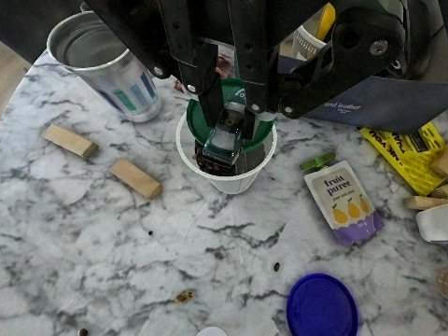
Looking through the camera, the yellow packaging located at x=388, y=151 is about 34 cm away.
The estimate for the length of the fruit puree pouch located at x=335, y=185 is 11 cm.
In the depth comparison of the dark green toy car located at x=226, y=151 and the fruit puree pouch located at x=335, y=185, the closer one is the dark green toy car.
